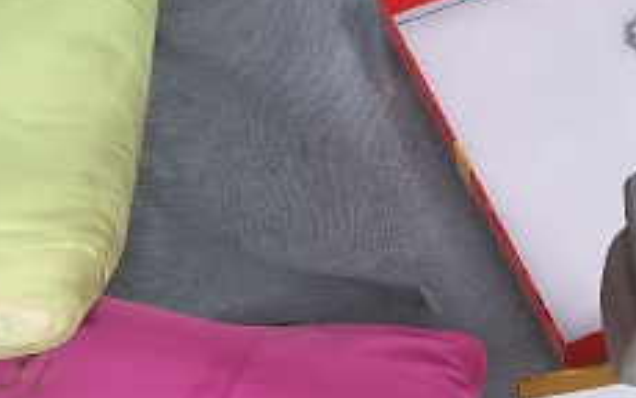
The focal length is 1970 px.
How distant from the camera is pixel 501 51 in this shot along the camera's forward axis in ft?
3.95

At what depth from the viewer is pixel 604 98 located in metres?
1.17

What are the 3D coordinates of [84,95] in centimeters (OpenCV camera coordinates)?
(-13.1, -5.8, 110.4)

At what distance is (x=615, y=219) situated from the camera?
1.13 meters

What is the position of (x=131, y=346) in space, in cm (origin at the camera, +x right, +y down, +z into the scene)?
(-9.3, 7.4, 98.6)

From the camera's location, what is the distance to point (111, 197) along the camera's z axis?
1028 millimetres

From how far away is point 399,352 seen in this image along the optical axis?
1044 mm

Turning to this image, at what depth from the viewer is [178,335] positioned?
1.00 m

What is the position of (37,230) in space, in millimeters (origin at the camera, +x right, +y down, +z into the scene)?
(-139, 16, 975)

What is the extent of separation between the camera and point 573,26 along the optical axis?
120.5 cm

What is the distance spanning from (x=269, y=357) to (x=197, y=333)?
0.140 ft

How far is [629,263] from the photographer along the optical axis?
81.0 cm

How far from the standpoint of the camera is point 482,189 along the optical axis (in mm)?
1118
